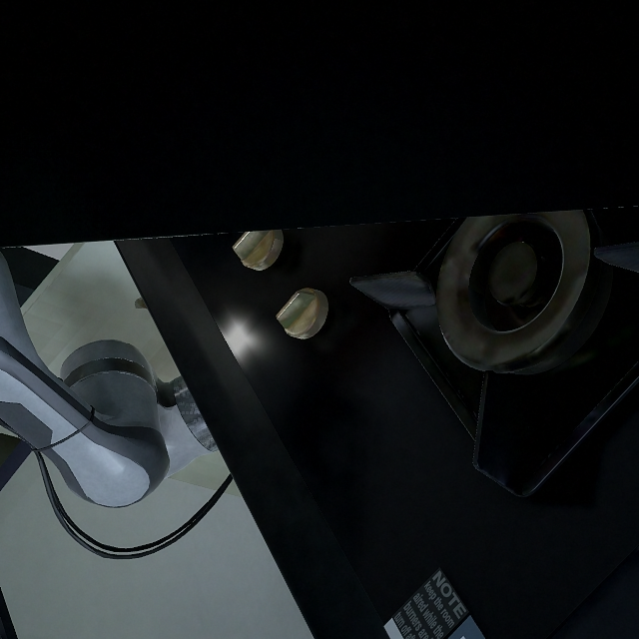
ok so the burner grate and the knob at pixel (x=309, y=302), which one is further away from the camera in this shot
Tell me briefly. My answer is the knob.
Tell me if the knob at pixel (x=309, y=302) is wider than 70 millimeters. Answer yes or no. no
